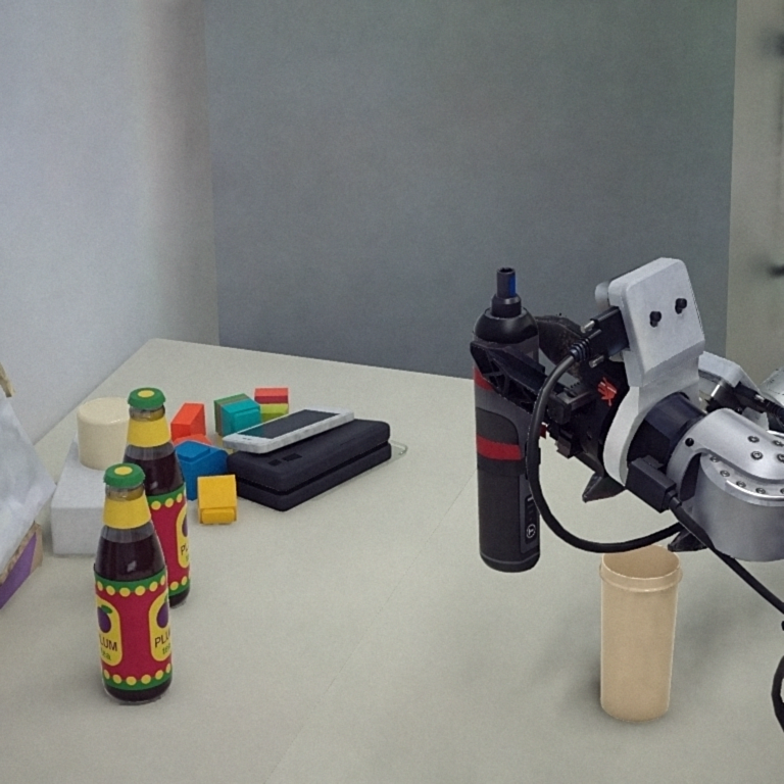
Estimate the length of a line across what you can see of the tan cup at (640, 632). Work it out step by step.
Real size ≈ 5.2 cm
Endpoints: (601, 634), (674, 632)
Size in pixels = sqrt((674 - 601)^2 + (634 - 632)^2) = 73 px
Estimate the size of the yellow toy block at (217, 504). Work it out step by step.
Real size ≈ 4.3 cm
Endpoints: (217, 475), (217, 523)
Size in pixels = 523 - 475 = 48 px
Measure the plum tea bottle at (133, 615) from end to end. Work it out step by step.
Real size ≈ 18.0 cm
Endpoints: (121, 463), (140, 702)
Size in pixels = sqrt((140 - 121)^2 + (702 - 463)^2) = 240 px
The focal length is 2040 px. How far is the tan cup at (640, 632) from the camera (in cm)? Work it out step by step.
Depth = focal length * real size / size in pixels = 2040 * 5.2 / 73 = 145.3 cm
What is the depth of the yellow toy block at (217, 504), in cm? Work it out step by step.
Depth = focal length * real size / size in pixels = 2040 * 4.3 / 48 = 182.8 cm
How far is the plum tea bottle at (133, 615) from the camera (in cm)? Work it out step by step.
Depth = focal length * real size / size in pixels = 2040 * 18.0 / 240 = 153.0 cm
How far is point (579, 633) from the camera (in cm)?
157.2
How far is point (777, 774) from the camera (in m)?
1.395
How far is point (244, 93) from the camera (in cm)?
204.3
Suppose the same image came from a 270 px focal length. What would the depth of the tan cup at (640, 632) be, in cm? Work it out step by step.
Depth = focal length * real size / size in pixels = 270 * 5.2 / 73 = 19.2 cm
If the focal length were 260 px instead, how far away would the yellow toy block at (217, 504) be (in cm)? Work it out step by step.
Depth = focal length * real size / size in pixels = 260 * 4.3 / 48 = 23.3 cm
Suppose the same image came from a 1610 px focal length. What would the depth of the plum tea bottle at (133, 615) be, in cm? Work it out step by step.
Depth = focal length * real size / size in pixels = 1610 * 18.0 / 240 = 120.8 cm
